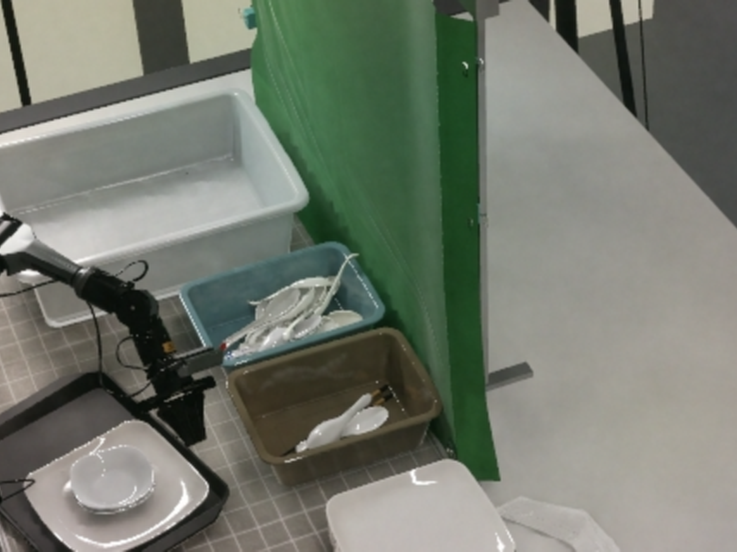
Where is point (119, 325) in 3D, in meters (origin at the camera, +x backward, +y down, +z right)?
(-3.245, 0.085, -0.427)

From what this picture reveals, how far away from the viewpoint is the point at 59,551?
2.848 m

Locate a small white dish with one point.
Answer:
(97, 470)

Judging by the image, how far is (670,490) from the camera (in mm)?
2888

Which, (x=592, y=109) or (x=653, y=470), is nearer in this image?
(x=653, y=470)

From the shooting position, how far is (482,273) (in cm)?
292.0

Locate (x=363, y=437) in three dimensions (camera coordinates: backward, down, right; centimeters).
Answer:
(-287.7, 24.6, -0.8)

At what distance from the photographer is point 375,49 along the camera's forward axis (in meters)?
2.825

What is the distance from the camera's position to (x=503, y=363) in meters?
3.126

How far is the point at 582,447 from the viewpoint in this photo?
2968 mm

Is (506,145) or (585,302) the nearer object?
(585,302)

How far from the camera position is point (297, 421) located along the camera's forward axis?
3035 mm

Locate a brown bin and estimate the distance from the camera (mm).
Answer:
[258,390], 3024 mm

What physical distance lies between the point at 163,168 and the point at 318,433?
79.5 cm

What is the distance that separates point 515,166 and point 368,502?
95.2cm

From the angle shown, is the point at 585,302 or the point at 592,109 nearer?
the point at 585,302

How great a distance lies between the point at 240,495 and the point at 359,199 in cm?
55.2

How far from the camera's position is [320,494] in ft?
9.572

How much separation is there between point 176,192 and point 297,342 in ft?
1.910
